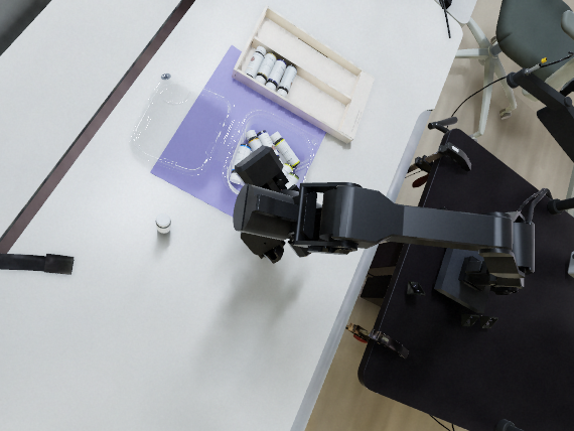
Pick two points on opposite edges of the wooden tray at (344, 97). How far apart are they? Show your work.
True size ~ 28.7 cm
Edge pixels: (247, 40), (364, 107)
Apparent size = sqrt((364 - 247)**2 + (107 - 40)**2) = 135 px
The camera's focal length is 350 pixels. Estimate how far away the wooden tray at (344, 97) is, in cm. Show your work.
Depth = focal length * true size / apparent size = 350 * 28.7 / 135 = 74.4 cm
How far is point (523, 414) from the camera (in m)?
0.915
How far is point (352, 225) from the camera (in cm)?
38.6
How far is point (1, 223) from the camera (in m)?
0.544
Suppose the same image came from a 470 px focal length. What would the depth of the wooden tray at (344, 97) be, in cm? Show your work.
Depth = focal length * true size / apparent size = 470 * 28.7 / 135 = 99.9 cm
